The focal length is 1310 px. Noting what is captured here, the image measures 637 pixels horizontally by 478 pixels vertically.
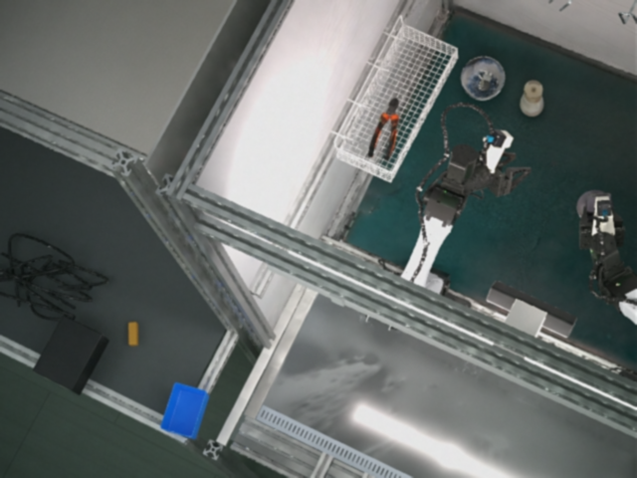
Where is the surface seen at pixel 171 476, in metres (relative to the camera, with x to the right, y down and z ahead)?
(-0.450, 0.728, 4.006)

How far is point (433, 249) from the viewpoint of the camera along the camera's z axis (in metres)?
2.856

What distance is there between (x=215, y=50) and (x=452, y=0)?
1.360 m

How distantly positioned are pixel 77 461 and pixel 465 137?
5.278 feet

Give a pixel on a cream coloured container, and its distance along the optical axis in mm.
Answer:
(535, 102), 3347 mm

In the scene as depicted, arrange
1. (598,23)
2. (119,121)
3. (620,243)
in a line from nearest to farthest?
(620,243)
(598,23)
(119,121)

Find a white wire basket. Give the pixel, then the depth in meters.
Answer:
(435, 92), 3.049 meters

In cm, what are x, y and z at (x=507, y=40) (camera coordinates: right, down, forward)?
(50.5, -53.2, 349.8)

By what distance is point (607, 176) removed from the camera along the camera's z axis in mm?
3354

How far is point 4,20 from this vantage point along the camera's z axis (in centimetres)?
367.8

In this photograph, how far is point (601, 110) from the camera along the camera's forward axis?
341.0cm

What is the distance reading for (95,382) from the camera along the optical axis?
10.932ft

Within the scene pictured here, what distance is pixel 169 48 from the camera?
11.802 feet

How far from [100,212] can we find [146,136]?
0.793ft

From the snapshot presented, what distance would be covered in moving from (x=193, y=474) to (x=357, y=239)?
1.071 m

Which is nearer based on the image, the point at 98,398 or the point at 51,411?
the point at 98,398

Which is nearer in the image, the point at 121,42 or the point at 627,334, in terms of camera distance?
the point at 627,334

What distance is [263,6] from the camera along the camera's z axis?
2.471 metres

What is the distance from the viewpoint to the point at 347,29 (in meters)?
2.801
